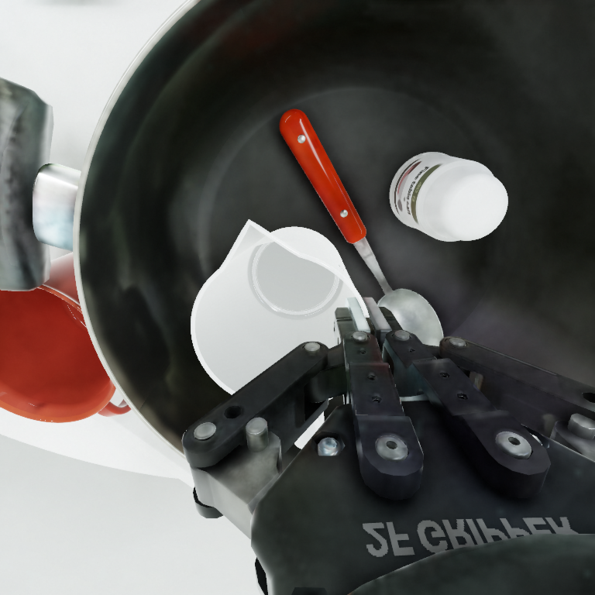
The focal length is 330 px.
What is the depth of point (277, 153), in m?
0.207
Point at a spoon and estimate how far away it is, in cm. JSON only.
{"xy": [423, 314], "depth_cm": 23.8}
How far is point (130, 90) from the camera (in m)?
0.110
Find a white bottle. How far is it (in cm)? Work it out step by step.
Position in the image: (473, 205)
Opposite edges: (438, 239), (458, 158)
Apparent span = sqrt((458 - 438)^2 + (239 - 158)^2) = 83 px
Real span: about 3.9 cm
Distance = focal length * real span / apparent span = 330 * 3.9 / 83 = 15.5 cm
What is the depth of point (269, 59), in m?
0.169
